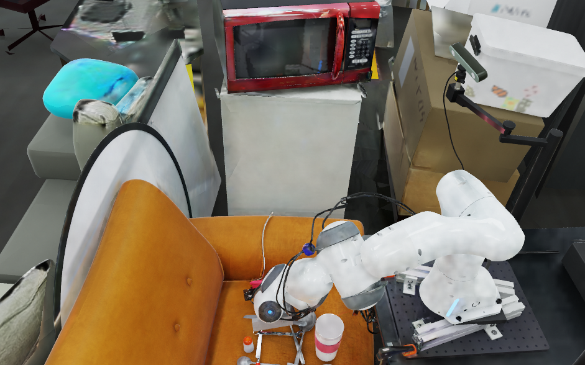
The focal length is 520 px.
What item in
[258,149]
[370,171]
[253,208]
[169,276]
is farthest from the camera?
[370,171]

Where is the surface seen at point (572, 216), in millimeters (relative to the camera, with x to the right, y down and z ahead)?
(1524, 185, 2860)

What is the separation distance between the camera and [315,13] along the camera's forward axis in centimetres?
154.4

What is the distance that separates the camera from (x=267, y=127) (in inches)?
70.56

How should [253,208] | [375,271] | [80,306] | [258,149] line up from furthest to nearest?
1. [253,208]
2. [258,149]
3. [80,306]
4. [375,271]

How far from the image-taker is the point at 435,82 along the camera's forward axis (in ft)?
7.363

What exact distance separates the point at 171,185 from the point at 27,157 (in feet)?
4.467

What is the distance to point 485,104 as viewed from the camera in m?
2.168

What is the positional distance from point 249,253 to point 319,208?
33.1 centimetres

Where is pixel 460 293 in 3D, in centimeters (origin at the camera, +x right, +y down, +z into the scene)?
(43.8, 29.0, 136.2)

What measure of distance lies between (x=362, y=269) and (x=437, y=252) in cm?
17.5

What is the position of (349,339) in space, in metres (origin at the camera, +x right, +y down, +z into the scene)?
(0.194, 0.534, 1.772)

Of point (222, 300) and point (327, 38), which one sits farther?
point (222, 300)

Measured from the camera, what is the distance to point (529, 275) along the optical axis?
161.8cm

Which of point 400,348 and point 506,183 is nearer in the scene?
point 400,348

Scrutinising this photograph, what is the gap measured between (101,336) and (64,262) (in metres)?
0.235

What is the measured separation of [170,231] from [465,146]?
51.45 inches

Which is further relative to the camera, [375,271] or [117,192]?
[117,192]

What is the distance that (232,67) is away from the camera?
1.592 m

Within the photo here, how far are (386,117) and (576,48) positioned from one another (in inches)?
46.06

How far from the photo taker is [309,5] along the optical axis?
155.0cm

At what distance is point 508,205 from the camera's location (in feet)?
9.521

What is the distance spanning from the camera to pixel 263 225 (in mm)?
1944
